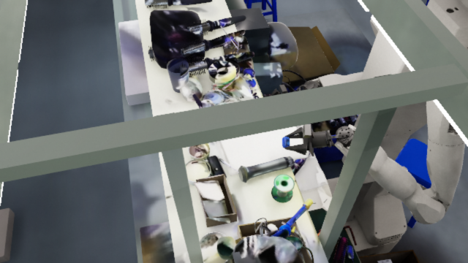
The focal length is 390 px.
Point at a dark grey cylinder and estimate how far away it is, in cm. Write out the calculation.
Location: (253, 171)
Opposite edges: (239, 175), (293, 163)
Size in the image = sqrt((293 - 239)^2 + (175 - 163)^2) = 55 px
True size ≈ 21.5 cm
Distance from the camera = focal length * true size / size in the image = 390 * 21.5 / 55 = 152.5 cm
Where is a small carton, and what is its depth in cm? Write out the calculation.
Location: (219, 199)
Opposite edges: (208, 176), (223, 224)
Size in the image = sqrt((223 - 208)^2 + (224 - 176)^2) = 50 px
True size ≈ 17.5 cm
Distance from the camera = focal length * true size / size in the image = 390 * 17.5 / 50 = 136.5 cm
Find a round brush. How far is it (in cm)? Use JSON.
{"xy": [208, 25], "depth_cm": 197.1}
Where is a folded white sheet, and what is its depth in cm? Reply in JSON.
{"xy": [311, 173], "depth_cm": 202.9}
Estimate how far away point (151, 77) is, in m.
1.818
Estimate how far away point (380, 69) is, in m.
1.424
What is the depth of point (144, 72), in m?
2.361
